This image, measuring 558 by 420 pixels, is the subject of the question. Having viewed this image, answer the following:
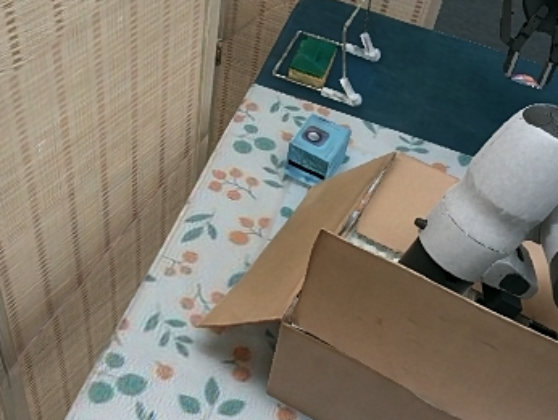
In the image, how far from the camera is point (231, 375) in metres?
0.969

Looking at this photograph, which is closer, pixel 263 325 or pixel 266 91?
pixel 263 325

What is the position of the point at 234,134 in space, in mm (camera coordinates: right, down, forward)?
(-74, -125, 1258)

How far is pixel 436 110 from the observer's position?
1375 mm

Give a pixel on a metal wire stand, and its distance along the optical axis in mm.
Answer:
[366,41], 1413 mm

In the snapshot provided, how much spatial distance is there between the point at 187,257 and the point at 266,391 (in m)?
0.236

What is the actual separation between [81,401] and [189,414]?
13.3 cm

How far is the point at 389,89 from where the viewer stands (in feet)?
4.579

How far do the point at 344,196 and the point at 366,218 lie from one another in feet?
0.230

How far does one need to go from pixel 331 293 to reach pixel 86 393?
360 mm

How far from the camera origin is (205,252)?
1090mm

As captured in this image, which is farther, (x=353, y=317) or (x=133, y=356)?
(x=133, y=356)

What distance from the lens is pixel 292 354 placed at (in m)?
0.860

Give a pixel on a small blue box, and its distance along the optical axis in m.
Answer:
(312, 167), 1.174 m

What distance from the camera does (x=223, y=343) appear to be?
0.997 metres

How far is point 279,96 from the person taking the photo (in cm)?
133.8

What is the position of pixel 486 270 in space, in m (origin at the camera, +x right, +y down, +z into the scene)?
(0.204, 0.060, 0.751)

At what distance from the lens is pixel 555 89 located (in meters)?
1.466

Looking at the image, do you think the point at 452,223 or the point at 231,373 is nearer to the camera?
the point at 452,223
